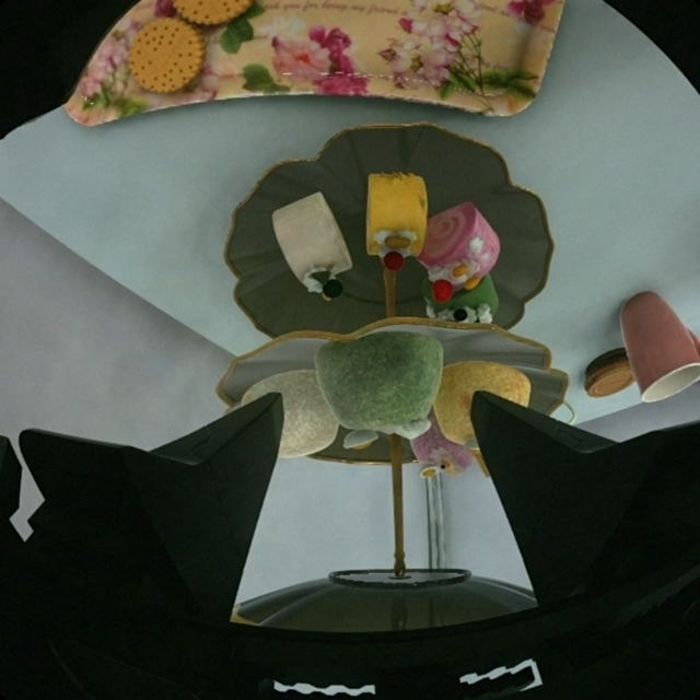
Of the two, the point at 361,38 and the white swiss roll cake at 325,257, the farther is the white swiss roll cake at 325,257.
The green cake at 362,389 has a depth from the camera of 123 mm.
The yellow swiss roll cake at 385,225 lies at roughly 186 mm from the camera.
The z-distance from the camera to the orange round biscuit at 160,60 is 118 mm.
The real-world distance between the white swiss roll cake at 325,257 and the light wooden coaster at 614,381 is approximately 453 mm.
